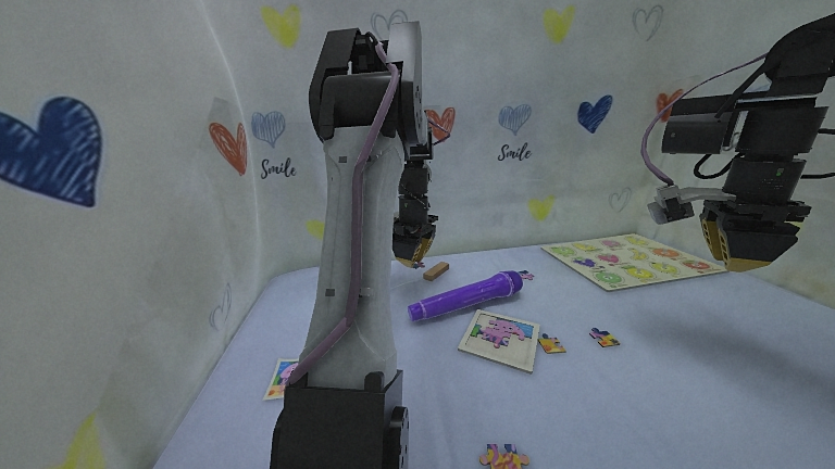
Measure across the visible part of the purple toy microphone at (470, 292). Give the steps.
Real size ≈ 23.3 cm
Endpoints: (407, 310), (521, 279)
Apparent size = √((521 - 407)² + (310 - 279)²) = 118 px
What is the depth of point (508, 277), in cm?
53.8
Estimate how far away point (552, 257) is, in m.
0.707
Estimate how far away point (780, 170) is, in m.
0.313
